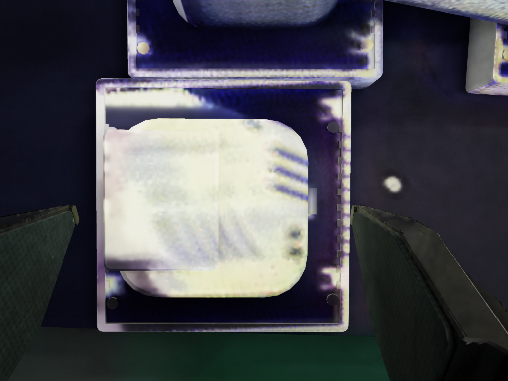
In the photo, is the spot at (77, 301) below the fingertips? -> yes
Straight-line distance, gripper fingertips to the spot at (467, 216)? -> 10.3 centimeters
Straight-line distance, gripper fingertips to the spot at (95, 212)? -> 6.4 centimeters
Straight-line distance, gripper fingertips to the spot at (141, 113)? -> 4.9 centimeters
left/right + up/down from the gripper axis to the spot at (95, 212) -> left: 5.0 centimeters / down: 2.3 centimeters
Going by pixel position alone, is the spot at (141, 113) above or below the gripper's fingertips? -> above
